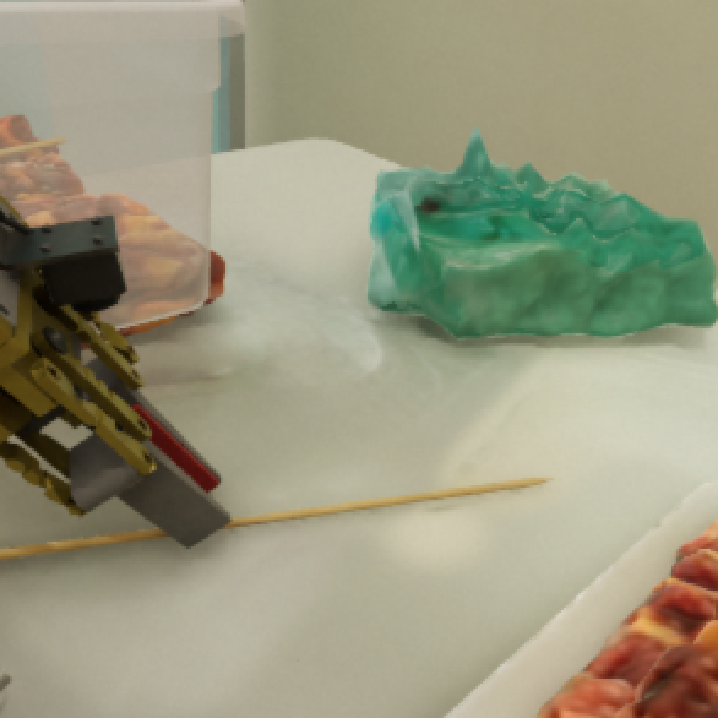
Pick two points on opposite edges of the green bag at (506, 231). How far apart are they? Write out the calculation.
True size ≈ 23.6 cm
Endpoints: (370, 234), (700, 229)
Size in the image = √((700 - 370)² + (234 - 229)²) = 330 px
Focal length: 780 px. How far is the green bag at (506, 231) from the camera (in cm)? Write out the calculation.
Distance from the camera = focal length × true size / size in the image = 780 × 23.6 / 330 = 55.8 cm
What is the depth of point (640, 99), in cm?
95.6
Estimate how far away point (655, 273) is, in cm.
53.4
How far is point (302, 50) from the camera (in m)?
1.246
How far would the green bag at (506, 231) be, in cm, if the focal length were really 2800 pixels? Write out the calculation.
Distance from the camera = focal length × true size / size in the image = 2800 × 23.6 / 330 = 200.2 cm
